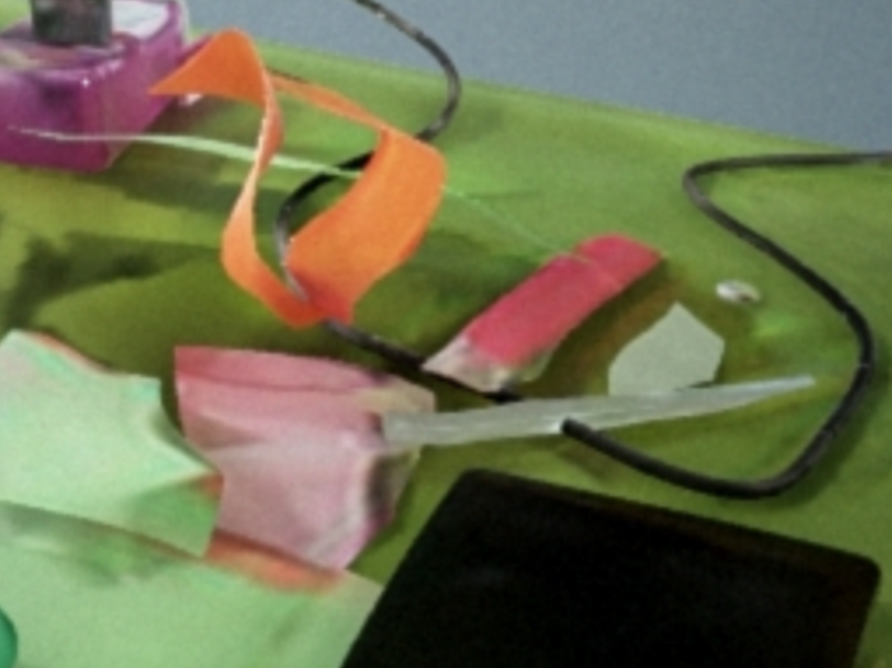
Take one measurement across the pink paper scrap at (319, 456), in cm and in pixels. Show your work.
Physical size ≈ 5.2 cm
Edge pixels: (182, 415), (406, 482)
Size in the image = √((406 − 182)² + (482 − 415)²) = 234 px
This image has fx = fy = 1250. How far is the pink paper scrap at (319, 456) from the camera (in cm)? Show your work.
Depth = focal length × physical size / size in the image = 1250 × 5.2 / 234 = 27.8 cm
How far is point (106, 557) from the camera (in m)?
0.243
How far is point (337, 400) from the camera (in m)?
0.295
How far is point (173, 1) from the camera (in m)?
0.484
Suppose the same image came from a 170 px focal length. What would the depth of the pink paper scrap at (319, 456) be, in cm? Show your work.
Depth = focal length × physical size / size in the image = 170 × 5.2 / 234 = 3.8 cm
